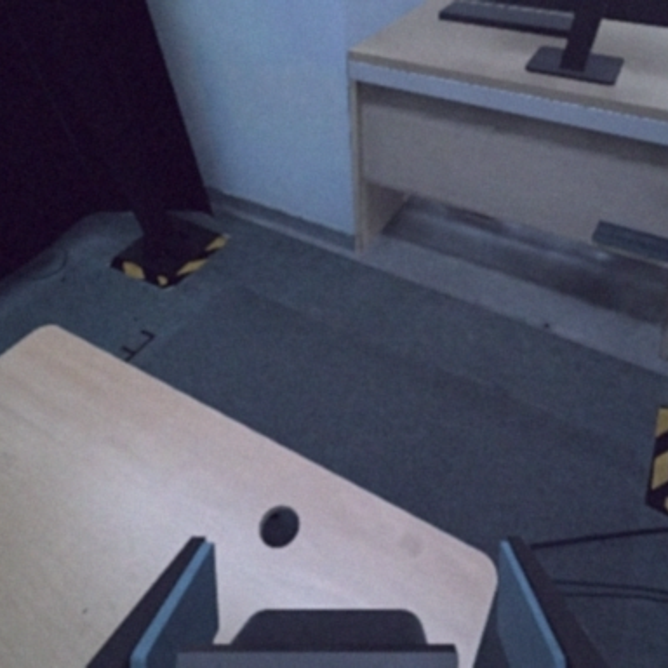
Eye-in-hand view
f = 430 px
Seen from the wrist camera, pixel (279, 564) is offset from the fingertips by 106 millimetres left.
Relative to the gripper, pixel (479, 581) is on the right.
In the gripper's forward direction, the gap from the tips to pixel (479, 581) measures 324 millimetres.
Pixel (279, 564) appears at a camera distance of 496 millimetres.
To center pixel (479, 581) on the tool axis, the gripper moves 123 millimetres right and 256 millimetres down.
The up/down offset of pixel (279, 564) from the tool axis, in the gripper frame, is 244 millimetres down.
